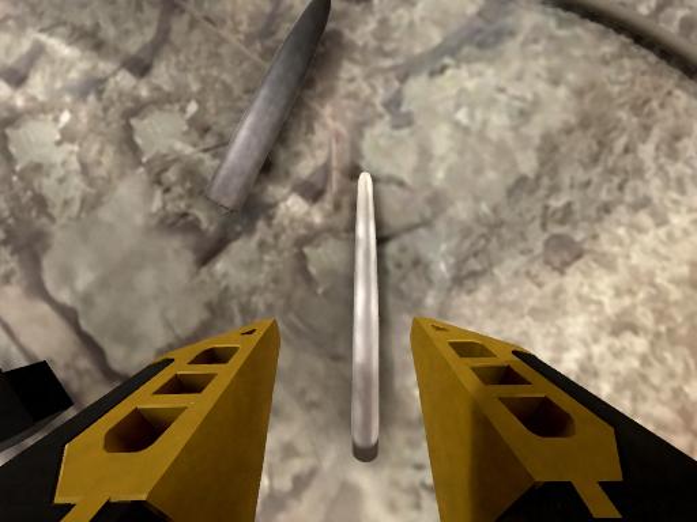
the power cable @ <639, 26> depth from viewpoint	14.7cm
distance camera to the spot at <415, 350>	8.9cm
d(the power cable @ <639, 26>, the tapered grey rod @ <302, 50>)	22.0cm
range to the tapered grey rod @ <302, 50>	14.2cm
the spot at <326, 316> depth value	15.4cm
